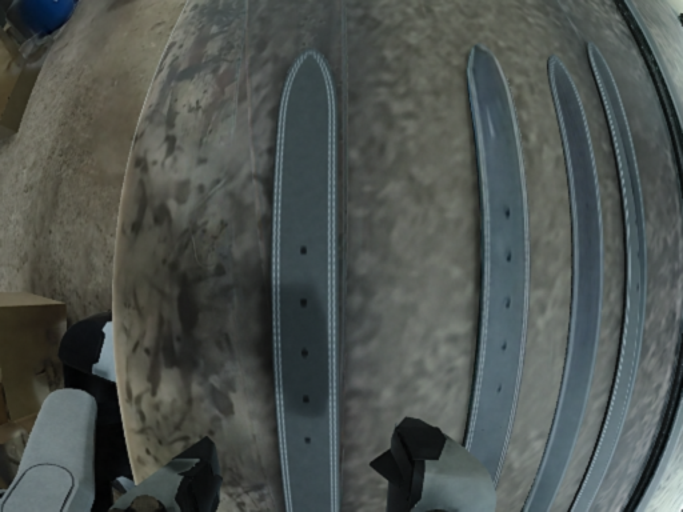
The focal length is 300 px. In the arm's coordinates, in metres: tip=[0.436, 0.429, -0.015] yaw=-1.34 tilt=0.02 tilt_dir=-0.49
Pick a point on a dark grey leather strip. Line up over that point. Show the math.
Dark grey leather strip: pixel (492, 322)
Where the gripper would land: (312, 409)
Error right in the image ≈ 0.098 m
Error up in the image ≈ 0.045 m
Image right, in the arm's axes = (cos(yaw), sin(yaw)) = (cos(-1.34), sin(-1.34)) = (0.229, -0.973)
Image up, in the arm's axes = (-sin(yaw), cos(yaw)) = (0.973, 0.229)
Move = error right * image right + error up * image up = 0.098 * (0.229, -0.973) + 0.045 * (0.973, 0.229) = (0.066, -0.085) m
Goal = tip + move = (0.436, 0.429) + (0.066, -0.085) = (0.502, 0.344) m
Length of the move = sqrt(0.066^2 + (-0.085)^2) = 0.108 m
Lined up before moving (within 0.02 m)? 0.108 >= 0.02, so no
